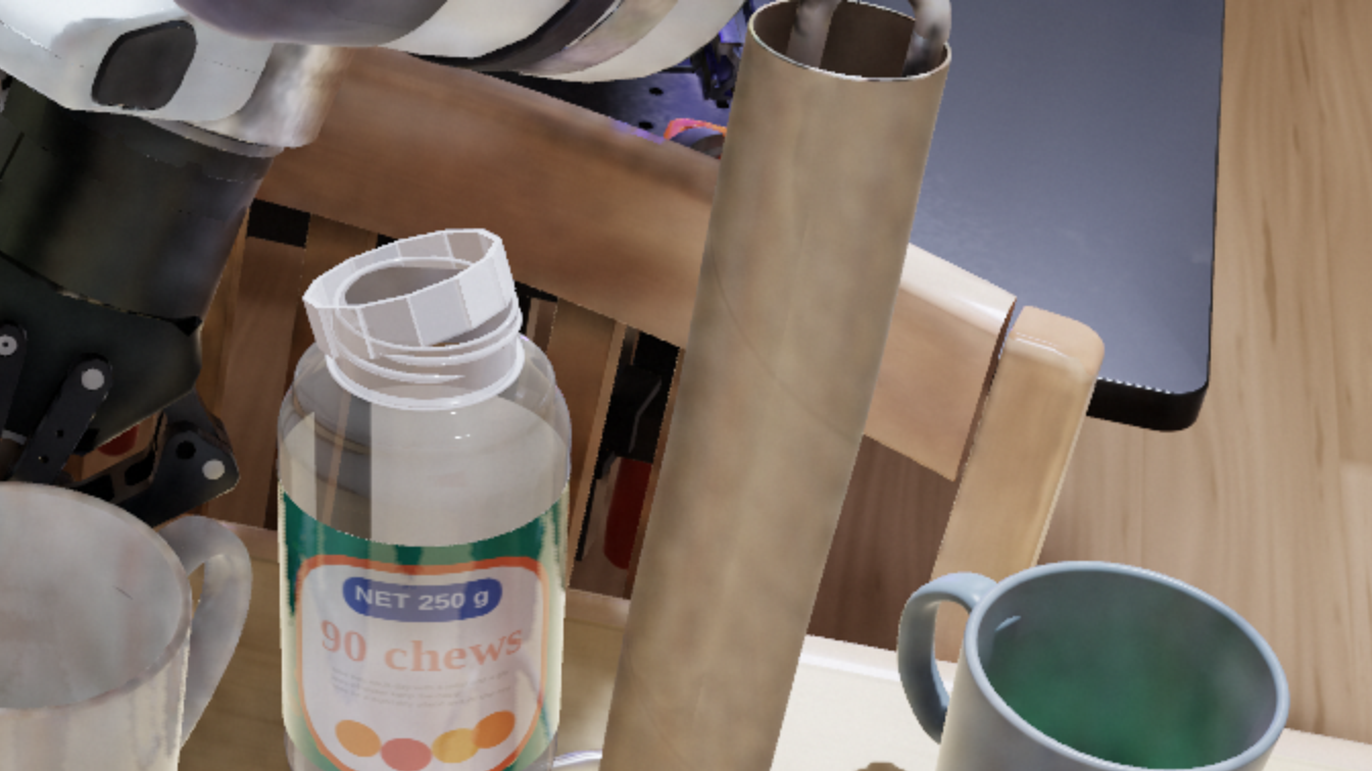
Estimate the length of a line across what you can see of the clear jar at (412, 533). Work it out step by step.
True size: about 7.8 cm
Edges: (279, 533), (567, 533)
Apparent size = 567 - 279 = 288 px
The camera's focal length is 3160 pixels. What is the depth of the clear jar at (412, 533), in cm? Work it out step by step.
Depth = focal length * true size / apparent size = 3160 * 7.8 / 288 = 85.6 cm
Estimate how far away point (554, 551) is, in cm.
85.2
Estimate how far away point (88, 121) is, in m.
0.801
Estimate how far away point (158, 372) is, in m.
0.861
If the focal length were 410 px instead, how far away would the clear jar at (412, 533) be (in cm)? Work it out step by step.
Depth = focal length * true size / apparent size = 410 * 7.8 / 288 = 11.1 cm
